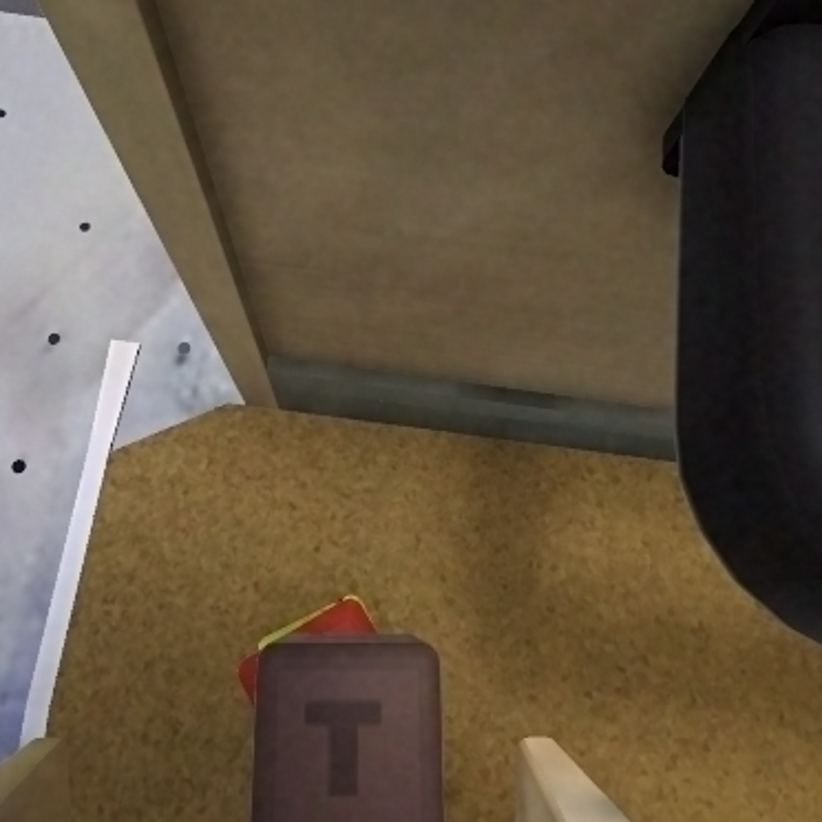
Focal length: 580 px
Where does the spot at pixel [412, 113] sit laterally compared with the fingertips in inches? Answer: right: 0.8in
Does the spot at pixel [661, 818] sit on the left-hand side of the gripper in this picture? (yes/no) Answer: no
vertical offset of the spot at pixel [661, 818] from the tool axis in the tool frame in inches? Answer: down: 2.8in
